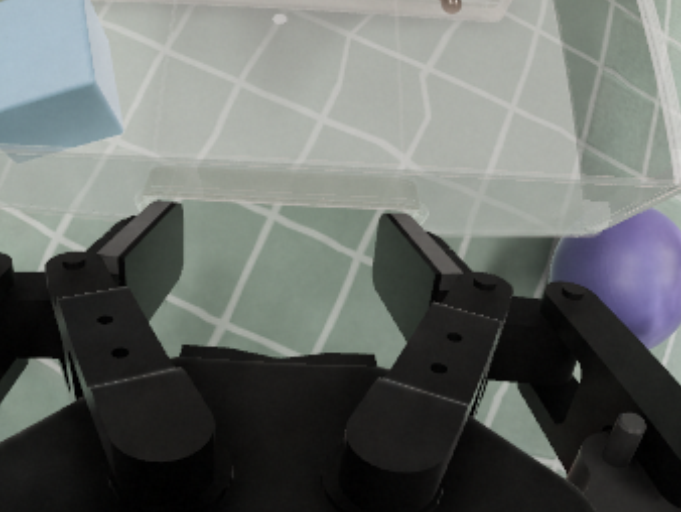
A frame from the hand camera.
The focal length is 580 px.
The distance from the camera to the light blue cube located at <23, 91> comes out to 12.3cm.
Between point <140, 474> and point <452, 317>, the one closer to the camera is point <140, 474>.
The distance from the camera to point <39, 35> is 12.6cm.
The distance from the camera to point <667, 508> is 7.1cm.
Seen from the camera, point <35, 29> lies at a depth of 12.6cm.
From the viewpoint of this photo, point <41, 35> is 12.6cm away.
